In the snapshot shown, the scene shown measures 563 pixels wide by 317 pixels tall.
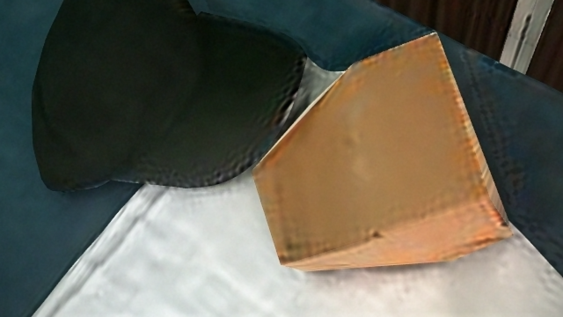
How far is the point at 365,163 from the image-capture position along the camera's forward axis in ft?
1.13

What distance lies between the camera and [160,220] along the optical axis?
415 millimetres

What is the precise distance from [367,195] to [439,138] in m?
0.06

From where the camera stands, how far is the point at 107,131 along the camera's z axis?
1.322 ft

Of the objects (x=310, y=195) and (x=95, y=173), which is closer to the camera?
(x=310, y=195)

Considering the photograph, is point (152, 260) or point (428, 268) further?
point (152, 260)

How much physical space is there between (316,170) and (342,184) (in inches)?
0.78

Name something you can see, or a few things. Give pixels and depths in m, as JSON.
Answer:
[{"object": "brown box", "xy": [418, 171], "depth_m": 0.334}, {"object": "black cap", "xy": [224, 84], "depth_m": 0.425}]

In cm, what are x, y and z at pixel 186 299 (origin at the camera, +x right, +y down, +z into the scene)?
(-6.6, 9.8, 38.3)

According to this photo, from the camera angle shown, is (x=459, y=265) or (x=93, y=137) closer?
(x=459, y=265)

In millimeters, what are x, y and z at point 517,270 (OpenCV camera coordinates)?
(151, 72, 352)

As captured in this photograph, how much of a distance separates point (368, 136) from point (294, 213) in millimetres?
68

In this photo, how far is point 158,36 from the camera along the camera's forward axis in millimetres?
422

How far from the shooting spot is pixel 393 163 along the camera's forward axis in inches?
13.36

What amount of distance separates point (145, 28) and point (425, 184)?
23.7cm

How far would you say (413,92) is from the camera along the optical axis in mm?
358

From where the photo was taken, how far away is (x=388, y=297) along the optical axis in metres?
0.36

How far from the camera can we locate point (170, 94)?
418 millimetres
